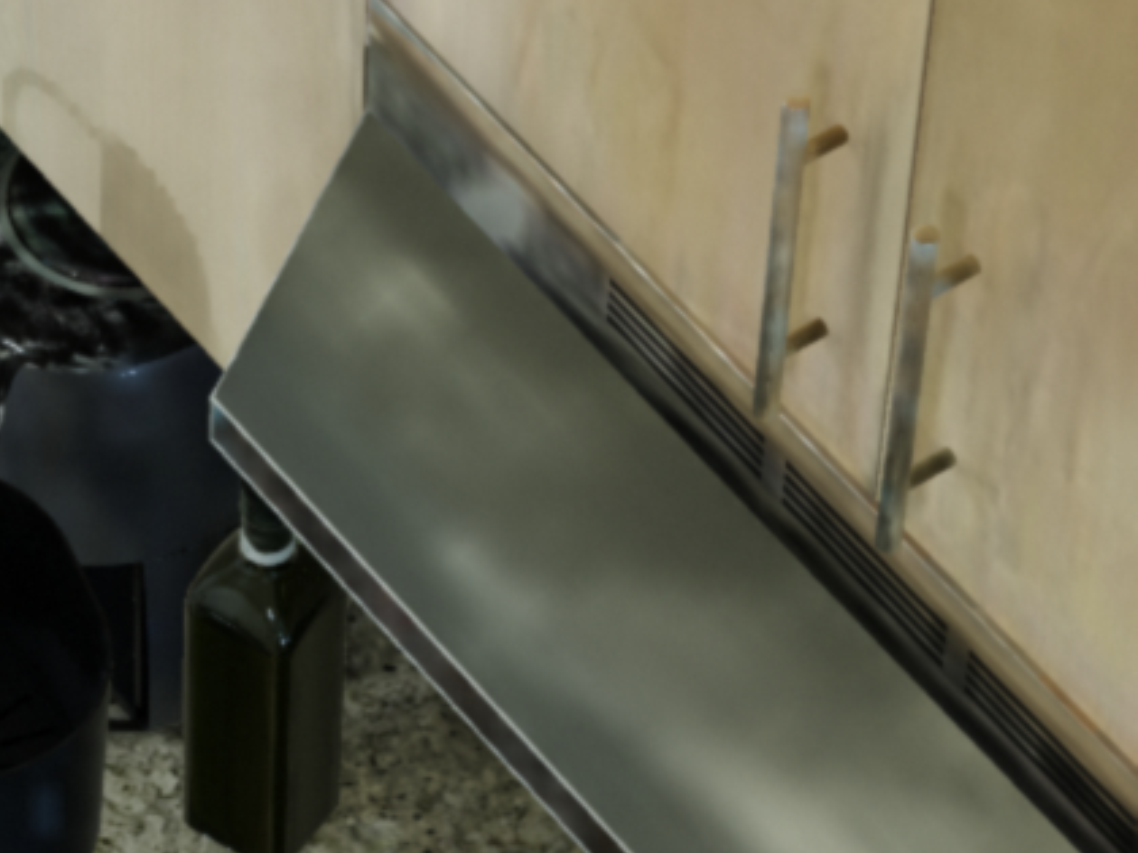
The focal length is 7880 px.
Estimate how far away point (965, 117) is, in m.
3.277
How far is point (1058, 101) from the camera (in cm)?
320.5
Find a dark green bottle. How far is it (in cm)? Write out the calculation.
Position in the image: (261, 691)
Endpoints: (184, 685), (343, 687)
Size in the image = √((343 - 184)² + (687 - 685)²) = 159 px
Physical size ≈ 9.4 cm
Depth = focal length × physical size / size in the image = 7880 × 9.4 / 159 = 465.9 cm
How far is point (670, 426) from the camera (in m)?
3.643
